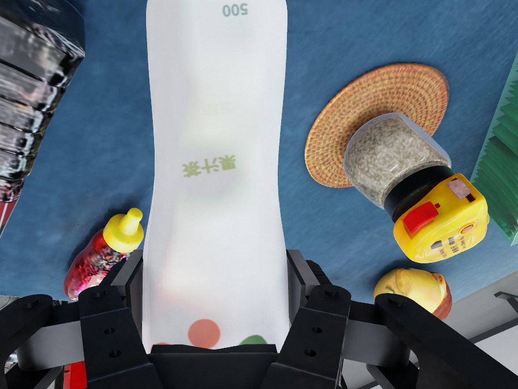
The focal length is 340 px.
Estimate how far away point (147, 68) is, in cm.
26.5
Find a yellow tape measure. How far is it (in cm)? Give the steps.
Location: (449, 225)
Edge pixels: (407, 256), (481, 193)
Size in the image = √((481 − 407)² + (256 − 193)²) = 97 px
True size ≈ 7.5 cm
Depth = focal length × true size ÷ size in the image = 340 × 7.5 ÷ 97 = 26.3 cm
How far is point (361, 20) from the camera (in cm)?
27.4
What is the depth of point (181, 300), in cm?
11.9
